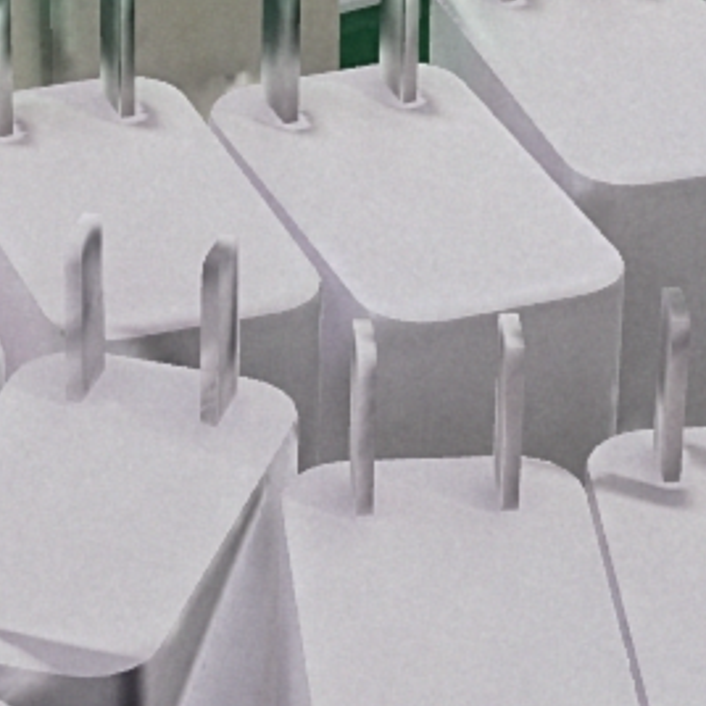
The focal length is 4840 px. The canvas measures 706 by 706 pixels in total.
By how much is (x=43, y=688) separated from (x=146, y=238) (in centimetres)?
7.4

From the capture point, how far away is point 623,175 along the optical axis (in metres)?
0.473

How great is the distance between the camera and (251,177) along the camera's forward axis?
47.3cm

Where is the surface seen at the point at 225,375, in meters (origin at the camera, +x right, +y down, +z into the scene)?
(-0.011, 0.002, 0.431)

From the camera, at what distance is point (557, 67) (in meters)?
0.493

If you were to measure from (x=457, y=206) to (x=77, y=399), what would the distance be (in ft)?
0.169

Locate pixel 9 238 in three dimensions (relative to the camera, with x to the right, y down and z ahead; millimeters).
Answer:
(-33, -11, 460)

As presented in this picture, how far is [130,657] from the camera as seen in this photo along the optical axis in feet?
1.309

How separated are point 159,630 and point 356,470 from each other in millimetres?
25

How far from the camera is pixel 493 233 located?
463 millimetres

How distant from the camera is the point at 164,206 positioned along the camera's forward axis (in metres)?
0.466

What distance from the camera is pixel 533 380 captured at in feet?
1.494

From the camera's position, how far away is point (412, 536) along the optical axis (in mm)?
416

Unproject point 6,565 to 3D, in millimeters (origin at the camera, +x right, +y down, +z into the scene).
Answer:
(-29, 18, 411)

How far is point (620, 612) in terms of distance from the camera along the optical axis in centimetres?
40.8
